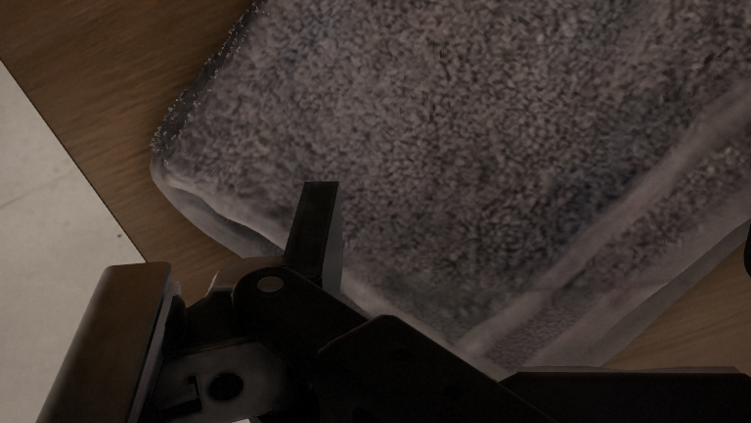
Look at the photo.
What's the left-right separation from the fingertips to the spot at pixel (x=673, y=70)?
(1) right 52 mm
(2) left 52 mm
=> (1) right 52 mm
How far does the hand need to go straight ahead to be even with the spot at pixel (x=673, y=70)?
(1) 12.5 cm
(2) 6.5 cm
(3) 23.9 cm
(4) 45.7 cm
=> (2) 6.5 cm
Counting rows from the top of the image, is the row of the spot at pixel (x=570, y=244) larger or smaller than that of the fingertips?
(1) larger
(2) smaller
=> (1) larger
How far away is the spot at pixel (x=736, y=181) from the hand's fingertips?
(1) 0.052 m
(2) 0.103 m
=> (2) 0.103 m
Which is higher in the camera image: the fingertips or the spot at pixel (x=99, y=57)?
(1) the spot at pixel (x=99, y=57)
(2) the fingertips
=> (1) the spot at pixel (x=99, y=57)
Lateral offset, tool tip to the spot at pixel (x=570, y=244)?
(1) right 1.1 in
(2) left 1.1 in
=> (1) right 1.1 in
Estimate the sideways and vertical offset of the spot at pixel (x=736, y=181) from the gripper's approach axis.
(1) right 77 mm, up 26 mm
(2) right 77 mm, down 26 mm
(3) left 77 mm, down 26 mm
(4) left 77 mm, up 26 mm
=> (2) right 77 mm, down 26 mm
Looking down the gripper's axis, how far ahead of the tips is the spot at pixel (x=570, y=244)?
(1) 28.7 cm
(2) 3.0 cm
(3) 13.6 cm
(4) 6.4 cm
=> (4) 6.4 cm
